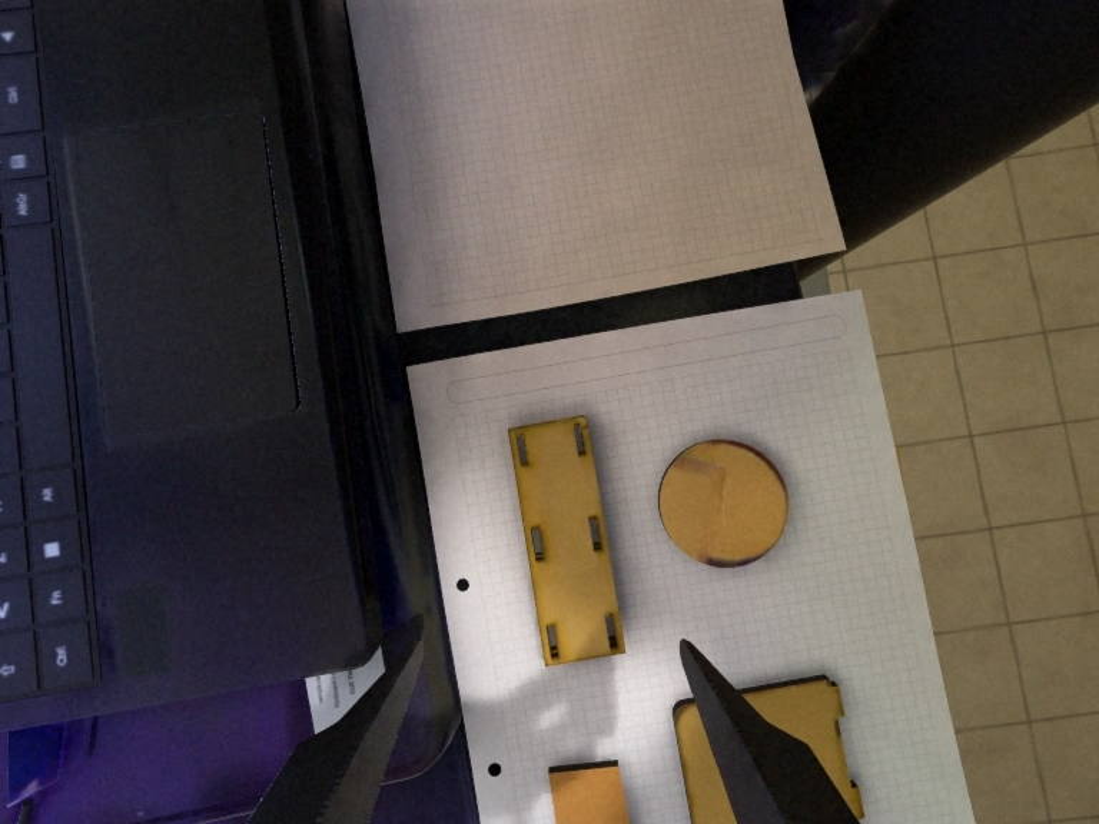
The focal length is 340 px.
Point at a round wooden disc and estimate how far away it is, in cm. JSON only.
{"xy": [721, 481], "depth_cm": 15.0}
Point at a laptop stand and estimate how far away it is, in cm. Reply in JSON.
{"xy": [377, 358], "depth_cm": 14.5}
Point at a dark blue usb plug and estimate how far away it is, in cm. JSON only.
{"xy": [49, 760], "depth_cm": 12.0}
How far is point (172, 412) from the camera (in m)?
0.127
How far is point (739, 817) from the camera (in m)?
0.072
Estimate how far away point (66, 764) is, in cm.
12.2
